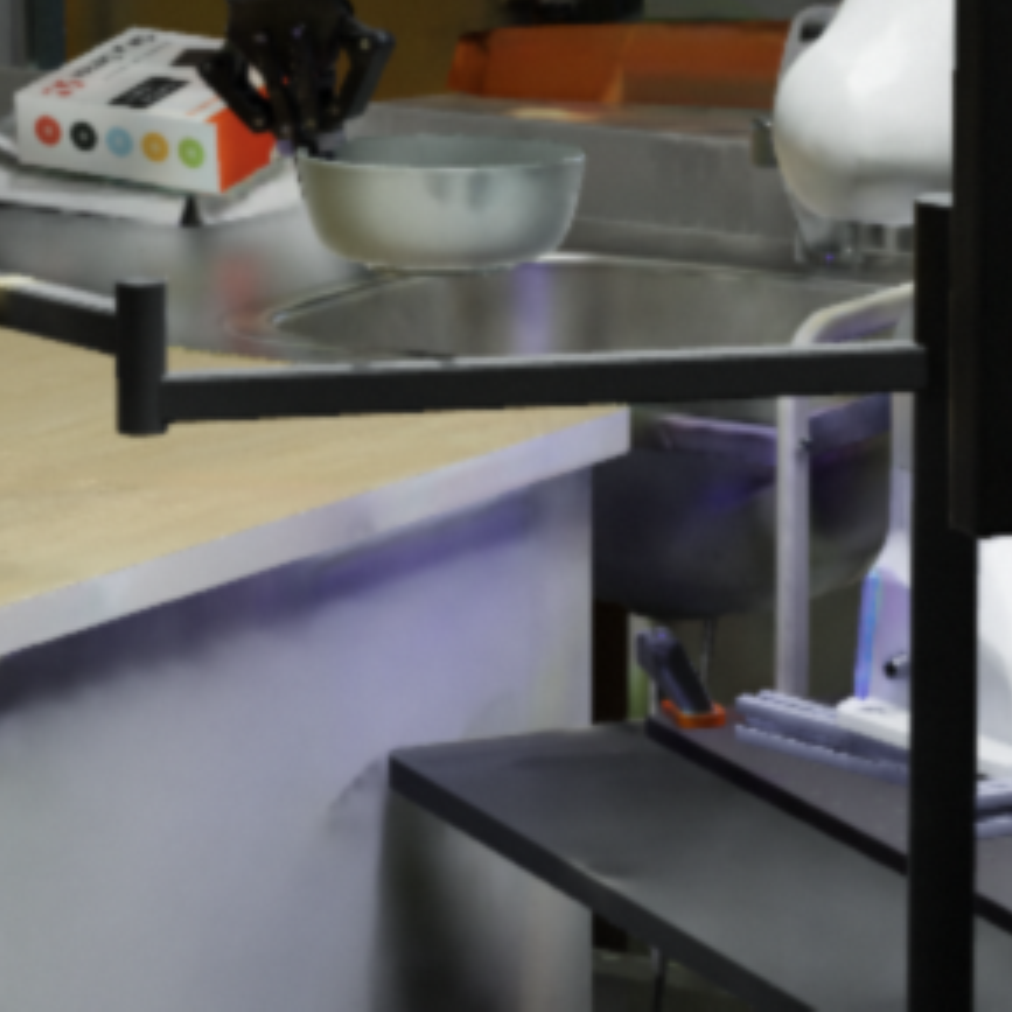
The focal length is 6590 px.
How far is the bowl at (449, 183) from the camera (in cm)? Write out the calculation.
Actual size ≈ 16.3 cm
Opposite edges: (304, 204), (574, 204)
Apparent size = 574 - 304 = 270 px
Distance = focal length * actual size / apparent size = 6590 * 16.3 / 270 = 397.8 cm
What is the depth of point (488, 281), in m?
4.384
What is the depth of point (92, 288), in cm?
428.2
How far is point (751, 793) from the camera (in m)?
3.636
